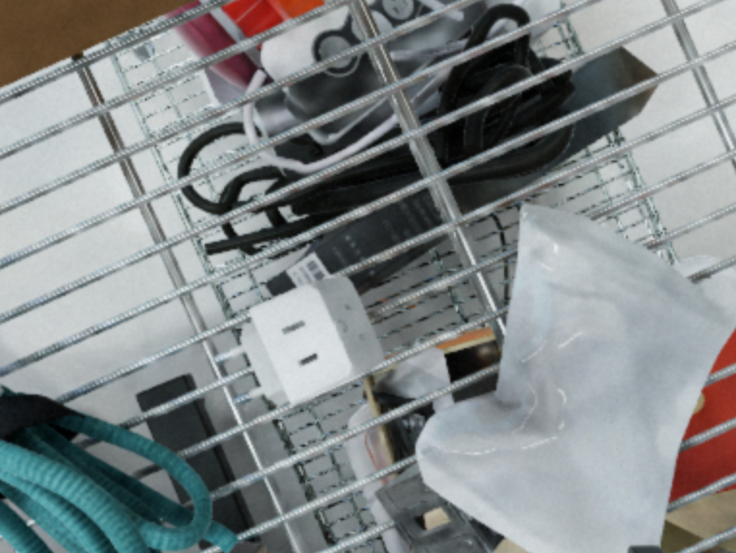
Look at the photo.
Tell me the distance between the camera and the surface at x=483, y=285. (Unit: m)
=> 0.291
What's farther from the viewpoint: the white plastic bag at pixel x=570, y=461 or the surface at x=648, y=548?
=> white plastic bag at pixel x=570, y=461
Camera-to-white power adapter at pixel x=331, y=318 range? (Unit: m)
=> 0.259
